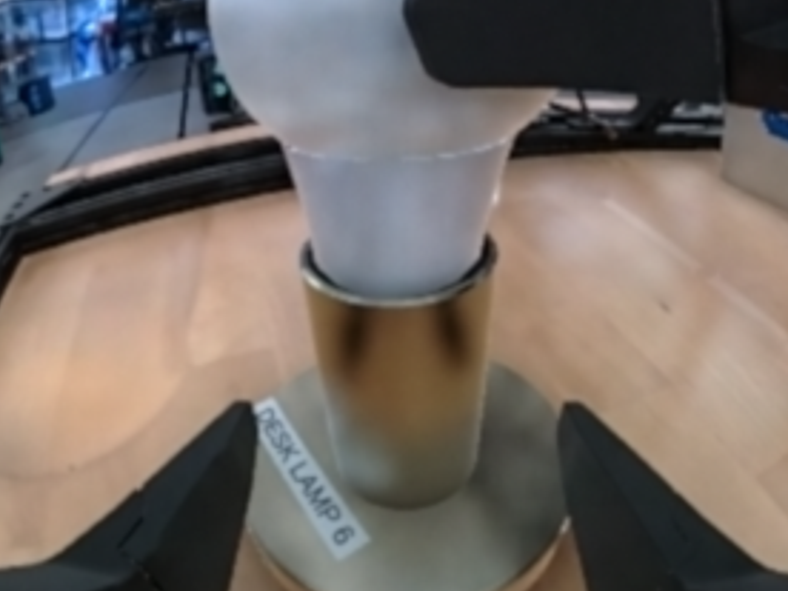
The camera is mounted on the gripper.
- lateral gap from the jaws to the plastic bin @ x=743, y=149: Right: 26cm.
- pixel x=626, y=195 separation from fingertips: 29cm.
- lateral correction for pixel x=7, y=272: Left: 25cm.
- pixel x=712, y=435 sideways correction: Right: 11cm.
